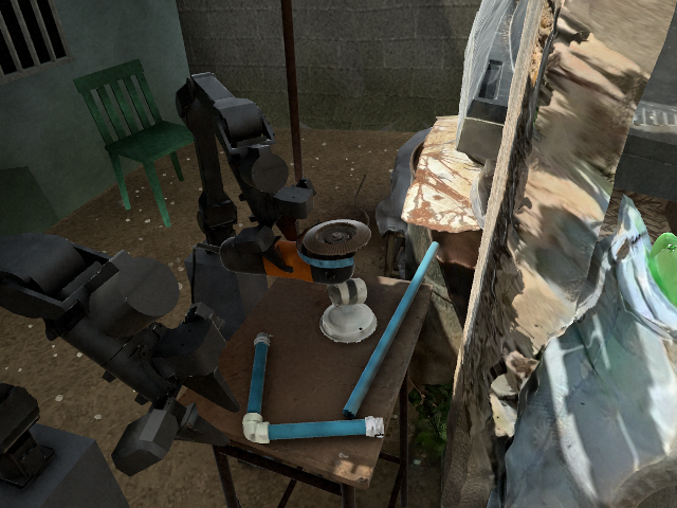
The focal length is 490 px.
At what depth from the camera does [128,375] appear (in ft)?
1.566

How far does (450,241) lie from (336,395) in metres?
0.616

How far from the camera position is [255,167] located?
2.310ft

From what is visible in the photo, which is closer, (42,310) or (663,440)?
(42,310)

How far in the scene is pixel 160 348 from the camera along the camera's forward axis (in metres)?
0.481

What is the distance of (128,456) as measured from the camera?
43.9cm

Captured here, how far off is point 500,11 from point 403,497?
51.62 inches

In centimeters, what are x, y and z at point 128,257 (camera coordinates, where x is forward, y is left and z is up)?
(42.7, 18.3, -0.3)

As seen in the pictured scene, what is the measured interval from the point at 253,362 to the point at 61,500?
34.8 centimetres

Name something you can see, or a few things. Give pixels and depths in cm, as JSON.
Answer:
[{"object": "pale blue-grey sack", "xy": [641, 399], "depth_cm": 78.3}, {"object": "long blue pipe", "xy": [391, 331], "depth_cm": 91.5}, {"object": "white lamp holder", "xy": [343, 323], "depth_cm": 93.0}]

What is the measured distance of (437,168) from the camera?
131.6cm

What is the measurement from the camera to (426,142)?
1.464 m

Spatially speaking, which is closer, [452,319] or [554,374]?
[554,374]

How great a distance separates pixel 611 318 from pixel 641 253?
126 millimetres

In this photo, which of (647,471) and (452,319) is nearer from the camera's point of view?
(647,471)

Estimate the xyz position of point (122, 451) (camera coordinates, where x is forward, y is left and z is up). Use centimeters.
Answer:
(44.3, 19.6, -17.8)

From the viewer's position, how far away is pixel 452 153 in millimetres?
1365

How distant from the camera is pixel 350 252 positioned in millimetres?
775
